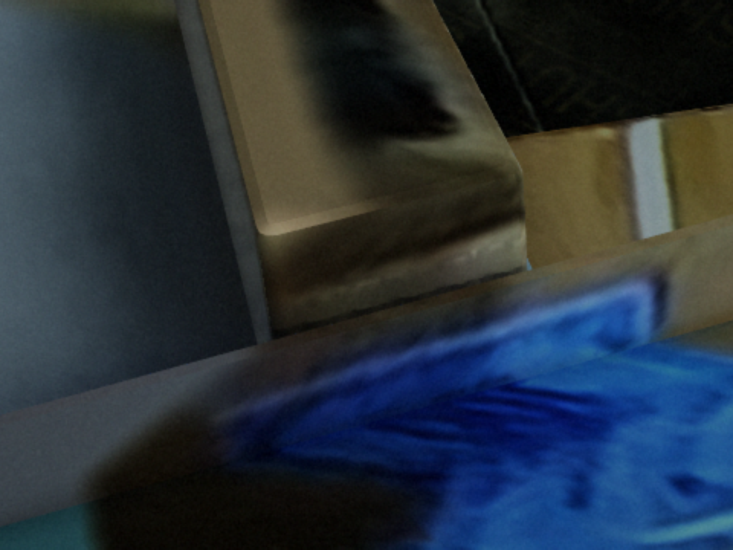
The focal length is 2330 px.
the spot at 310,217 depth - 42.9 centimetres
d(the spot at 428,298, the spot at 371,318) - 1.2 centimetres
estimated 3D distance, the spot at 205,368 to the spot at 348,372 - 2.9 centimetres
